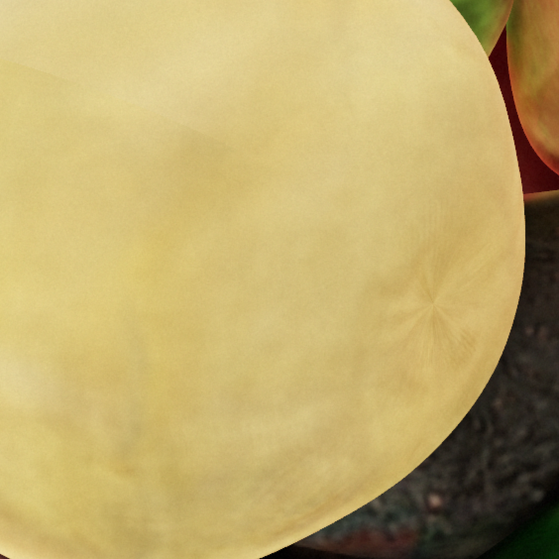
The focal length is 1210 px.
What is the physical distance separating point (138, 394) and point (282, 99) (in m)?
0.03

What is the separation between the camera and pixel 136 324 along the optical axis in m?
0.10

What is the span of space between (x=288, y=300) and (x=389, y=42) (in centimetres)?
2.5

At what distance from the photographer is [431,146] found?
109 millimetres

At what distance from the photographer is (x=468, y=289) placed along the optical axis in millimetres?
121

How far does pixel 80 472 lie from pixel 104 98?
1.26 inches

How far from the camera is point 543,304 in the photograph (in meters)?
0.16

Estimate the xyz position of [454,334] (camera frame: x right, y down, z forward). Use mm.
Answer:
(17, 6, 121)

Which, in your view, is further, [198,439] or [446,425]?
[446,425]

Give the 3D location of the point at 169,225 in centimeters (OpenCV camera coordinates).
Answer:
(-0.9, -0.4, 9.9)

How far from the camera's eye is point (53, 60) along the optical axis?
103 mm

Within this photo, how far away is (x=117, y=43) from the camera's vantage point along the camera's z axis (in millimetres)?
103

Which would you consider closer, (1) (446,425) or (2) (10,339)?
(2) (10,339)

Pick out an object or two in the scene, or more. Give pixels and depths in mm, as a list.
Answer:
- yellow round fruit [311, 268]: 103 mm

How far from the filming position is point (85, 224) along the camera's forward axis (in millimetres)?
99

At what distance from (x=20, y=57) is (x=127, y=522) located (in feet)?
0.14

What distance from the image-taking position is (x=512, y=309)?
0.13m
